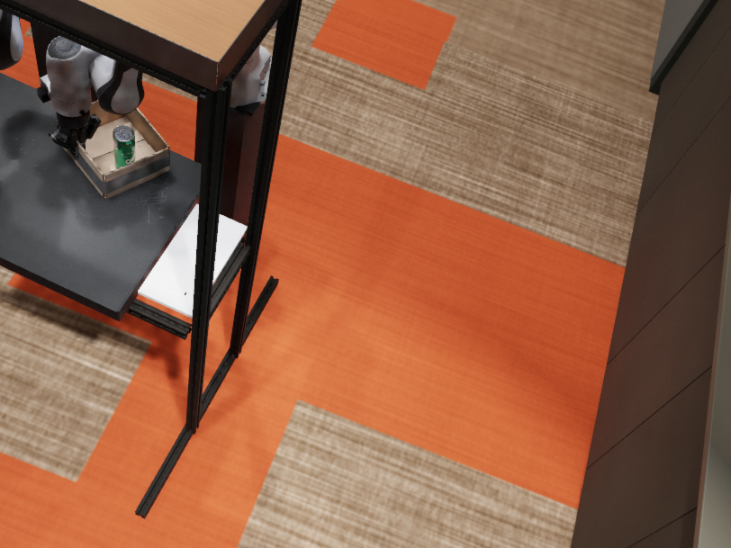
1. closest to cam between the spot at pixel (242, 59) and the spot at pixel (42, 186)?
spot at pixel (242, 59)
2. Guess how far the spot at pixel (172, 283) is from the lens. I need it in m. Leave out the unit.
2.05
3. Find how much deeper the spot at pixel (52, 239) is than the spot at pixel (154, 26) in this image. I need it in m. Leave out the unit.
0.67
